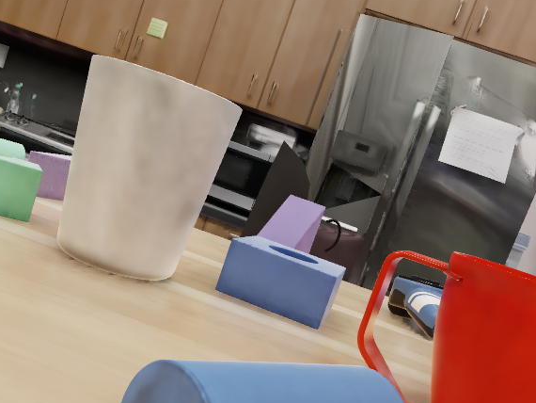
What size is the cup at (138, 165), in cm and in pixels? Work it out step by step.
Real span ≈ 11.7 cm
Edges: (104, 270), (169, 76)
Span in pixels = sqrt((169 - 104)^2 + (270 - 76)^2) = 205 px
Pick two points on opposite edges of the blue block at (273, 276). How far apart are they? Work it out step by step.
Real span ≈ 8.0 cm
Edges: (224, 259), (334, 299)
Span in pixels = sqrt((334 - 224)^2 + (299 - 259)^2) = 117 px
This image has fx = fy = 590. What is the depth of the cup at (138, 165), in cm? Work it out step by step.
Distance from the camera = focal length * real span / span in pixels = 590 * 11.7 / 205 = 33.7 cm
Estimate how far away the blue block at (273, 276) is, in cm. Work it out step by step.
Distance from the camera = focal length * real span / span in pixels = 590 * 8.0 / 117 = 40.3 cm
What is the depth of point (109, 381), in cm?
20.3
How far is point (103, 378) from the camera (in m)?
0.203
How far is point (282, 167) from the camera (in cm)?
58.2
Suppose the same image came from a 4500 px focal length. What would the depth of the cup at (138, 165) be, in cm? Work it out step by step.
Distance from the camera = focal length * real span / span in pixels = 4500 * 11.7 / 205 = 256.8 cm
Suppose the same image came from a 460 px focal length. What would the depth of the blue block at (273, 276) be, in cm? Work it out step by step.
Distance from the camera = focal length * real span / span in pixels = 460 * 8.0 / 117 = 31.5 cm
